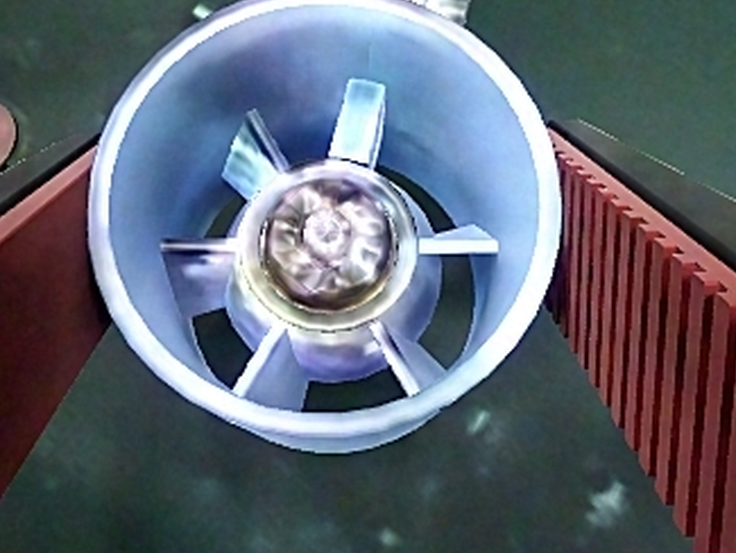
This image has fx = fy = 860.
Is point (84,488) nearer the camera than the light blue plastic housing at (275,82) is? no
Is point (270,470) nearer the camera than point (309,436) is? no
Is point (112,481) nearer the camera than point (488,166) is? no
What's the range from the camera to point (123,540)? Its depth is about 18.3 cm.
Tell me how far into the scene point (442,220) sits, measured from the camera. The depth is 18.7 cm.
